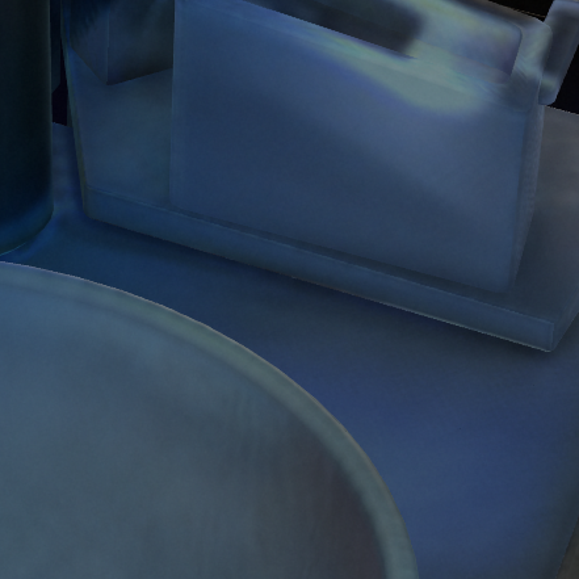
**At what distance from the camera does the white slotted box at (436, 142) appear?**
79.6 cm

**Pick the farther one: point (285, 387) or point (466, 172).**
Point (466, 172)

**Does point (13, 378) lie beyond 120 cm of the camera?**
No

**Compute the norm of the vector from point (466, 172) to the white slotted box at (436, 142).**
1.1 cm

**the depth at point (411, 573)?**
47.8 cm

